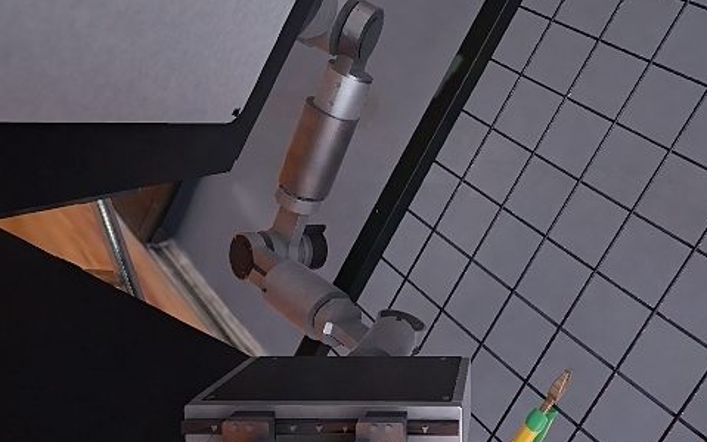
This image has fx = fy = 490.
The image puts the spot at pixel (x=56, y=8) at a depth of 20.1 centimetres.
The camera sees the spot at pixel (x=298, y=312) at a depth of 57.1 centimetres.
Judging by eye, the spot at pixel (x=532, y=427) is 46.0 centimetres from the camera.
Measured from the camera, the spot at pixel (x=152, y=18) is 24.1 centimetres away.
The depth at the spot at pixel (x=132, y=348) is 51.3 centimetres.
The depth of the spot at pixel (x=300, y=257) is 72.2 centimetres.
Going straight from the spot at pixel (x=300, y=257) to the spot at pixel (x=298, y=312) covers 15.9 centimetres.
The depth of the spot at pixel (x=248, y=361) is 38.7 centimetres.
